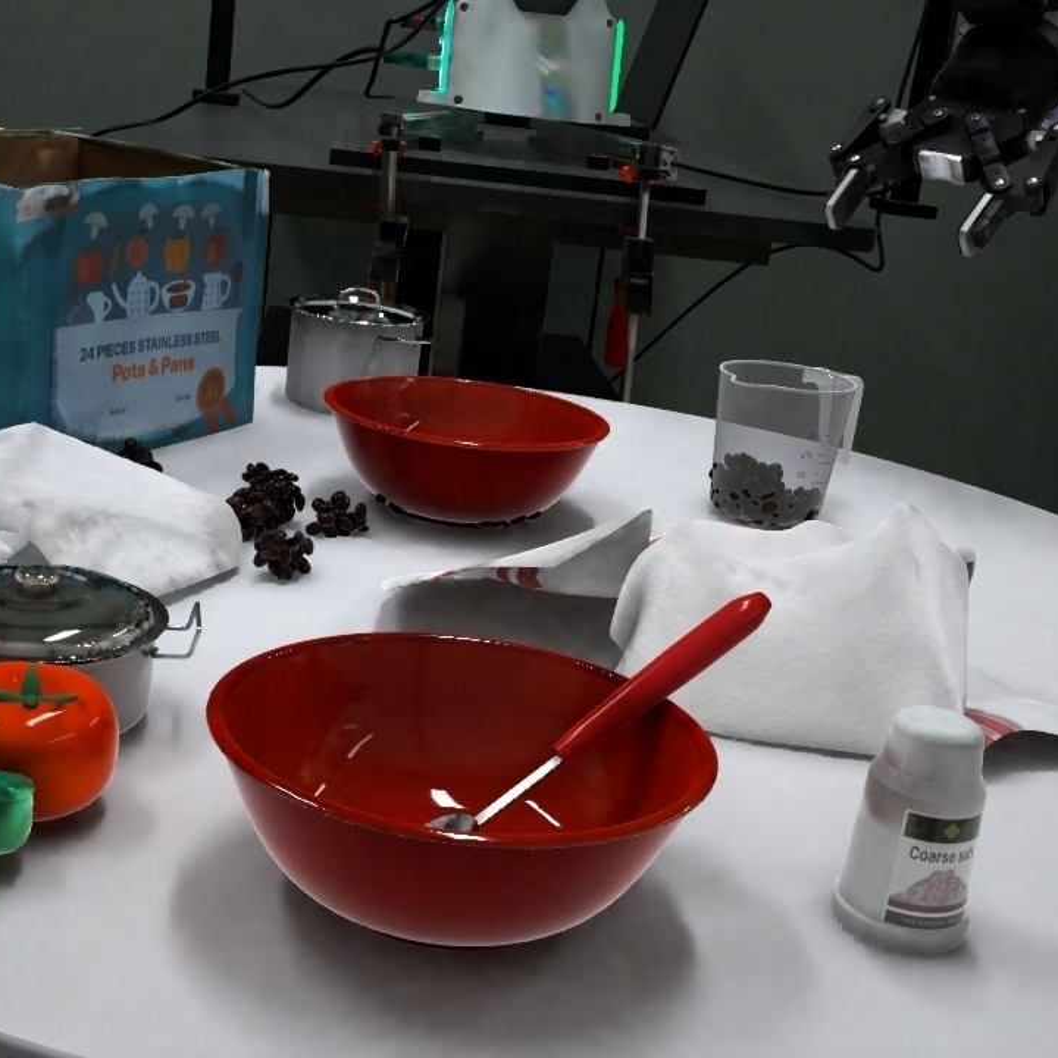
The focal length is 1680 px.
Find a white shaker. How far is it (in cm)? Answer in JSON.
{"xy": [932, 750], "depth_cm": 53.2}
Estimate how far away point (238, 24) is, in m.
2.44
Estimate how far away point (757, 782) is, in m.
0.66
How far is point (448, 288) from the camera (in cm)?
140.2
